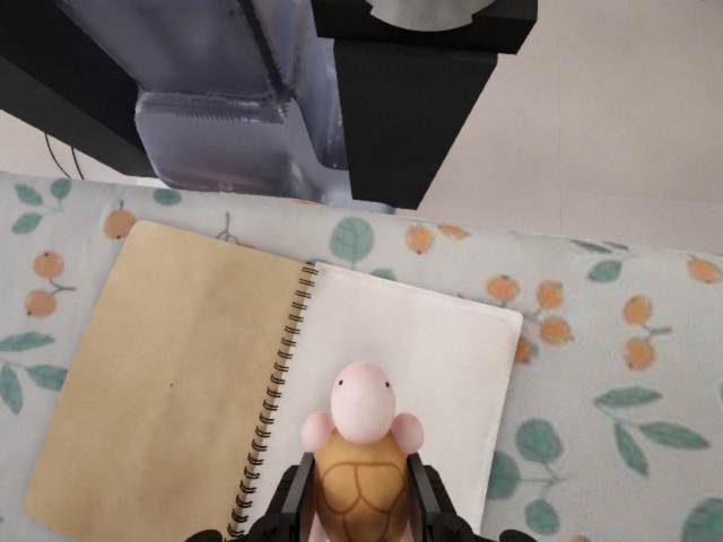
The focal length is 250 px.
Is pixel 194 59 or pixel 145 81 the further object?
pixel 145 81

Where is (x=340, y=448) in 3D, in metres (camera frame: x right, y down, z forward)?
(-0.009, 0.076, 0.106)

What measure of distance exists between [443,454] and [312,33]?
0.560 metres

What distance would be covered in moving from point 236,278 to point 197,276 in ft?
0.089

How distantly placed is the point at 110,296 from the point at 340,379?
7.21 inches

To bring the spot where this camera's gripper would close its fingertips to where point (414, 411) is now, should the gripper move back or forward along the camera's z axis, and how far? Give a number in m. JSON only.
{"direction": "forward", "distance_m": 0.051}

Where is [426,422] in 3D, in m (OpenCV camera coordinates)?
(0.043, 0.100, 0.164)

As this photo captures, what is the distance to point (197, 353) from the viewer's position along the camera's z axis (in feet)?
0.558

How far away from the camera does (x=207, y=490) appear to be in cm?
16.2

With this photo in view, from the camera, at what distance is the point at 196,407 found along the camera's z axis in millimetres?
168

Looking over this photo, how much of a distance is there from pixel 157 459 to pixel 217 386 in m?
0.055

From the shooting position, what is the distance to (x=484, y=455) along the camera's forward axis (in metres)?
0.160

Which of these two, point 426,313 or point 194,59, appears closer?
point 426,313

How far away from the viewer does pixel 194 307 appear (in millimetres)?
173

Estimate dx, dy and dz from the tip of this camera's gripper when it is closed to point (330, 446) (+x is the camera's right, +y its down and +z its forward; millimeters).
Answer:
(-14, -19, -5)

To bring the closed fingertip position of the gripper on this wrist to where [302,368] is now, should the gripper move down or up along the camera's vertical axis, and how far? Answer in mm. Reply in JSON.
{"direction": "up", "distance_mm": 31}

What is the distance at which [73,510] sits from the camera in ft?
0.516

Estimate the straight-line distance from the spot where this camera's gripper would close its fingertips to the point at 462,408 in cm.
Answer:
8.3

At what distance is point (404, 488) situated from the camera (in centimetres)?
10.2

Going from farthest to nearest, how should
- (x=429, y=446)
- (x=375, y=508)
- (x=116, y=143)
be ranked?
(x=116, y=143), (x=429, y=446), (x=375, y=508)

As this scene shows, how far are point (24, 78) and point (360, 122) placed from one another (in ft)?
1.305

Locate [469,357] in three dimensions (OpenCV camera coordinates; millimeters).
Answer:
(73, 58, 168)

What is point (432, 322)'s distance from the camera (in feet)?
0.571

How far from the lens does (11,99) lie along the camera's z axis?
13.14 inches

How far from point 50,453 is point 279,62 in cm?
42.1

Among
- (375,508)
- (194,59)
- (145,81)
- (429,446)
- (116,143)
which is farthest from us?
(116,143)

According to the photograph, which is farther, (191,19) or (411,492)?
(191,19)
